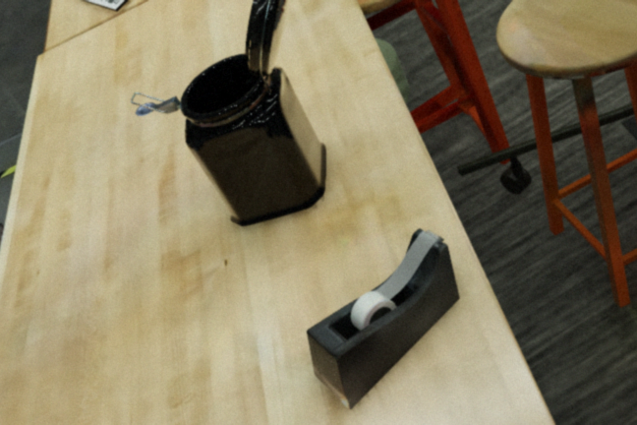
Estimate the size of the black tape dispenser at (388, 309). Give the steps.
Actual size ≈ 16.4 cm
Edges: (319, 379), (449, 250)
Apparent size = √((449 - 319)² + (379 - 250)²) = 183 px
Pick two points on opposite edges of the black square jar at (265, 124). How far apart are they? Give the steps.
Actual size ≈ 19.3 cm
Edges: (216, 62), (321, 196)
Apparent size = √((321 - 216)² + (196 - 62)²) = 170 px
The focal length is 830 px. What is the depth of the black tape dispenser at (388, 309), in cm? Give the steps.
Depth = focal length × actual size / apparent size = 830 × 16.4 / 183 = 74.4 cm
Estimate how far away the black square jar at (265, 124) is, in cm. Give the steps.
Depth = focal length × actual size / apparent size = 830 × 19.3 / 170 = 94.2 cm
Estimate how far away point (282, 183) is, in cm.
91.5
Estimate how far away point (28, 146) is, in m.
1.348
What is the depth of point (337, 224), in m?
0.900
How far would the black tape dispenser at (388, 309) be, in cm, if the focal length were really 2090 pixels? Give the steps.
Depth = focal length × actual size / apparent size = 2090 × 16.4 / 183 = 187.3 cm
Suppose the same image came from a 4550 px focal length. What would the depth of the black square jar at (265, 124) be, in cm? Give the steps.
Depth = focal length × actual size / apparent size = 4550 × 19.3 / 170 = 516.6 cm
